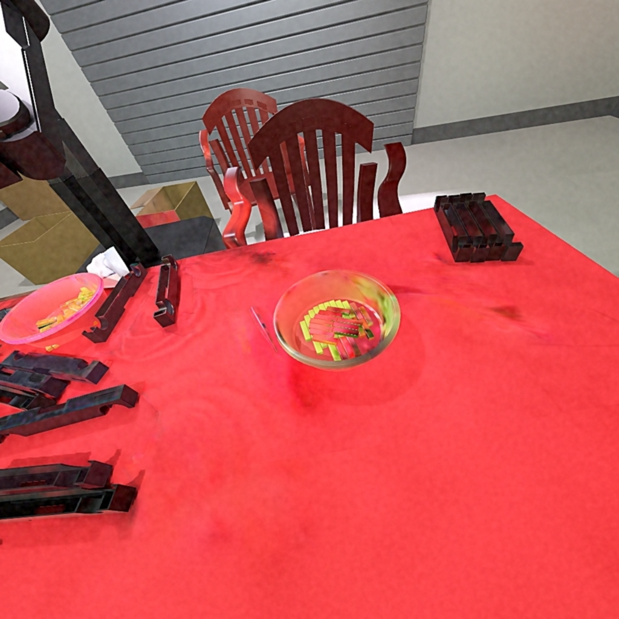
(1) how far past the housing near column 62, row 416 is the red plastic chair near column 286, row 126, depth-wise
No need to be exact.
Solution: About 0.42 metres
(2) Depth reading at the spot at pixel column 25, row 133? No need to be exact.
Solution: About 0.43 metres
(3) what depth is the spot at pixel column 164, row 208 at
No need to be exact.
Solution: About 1.58 metres
(4) Less than 0.57 metres from the camera: is that where the spot at pixel column 405, row 296 is? (yes/no)
Solution: Yes
(5) How far is it from the housing near column 62, row 416 over to the red plastic chair near column 286, row 126? No need to be exact.
Solution: About 0.84 metres
(6) Distance between the spot at pixel column 281, row 321 and the spot at pixel column 504, row 256 please
No need to be exact.
Solution: About 0.38 metres
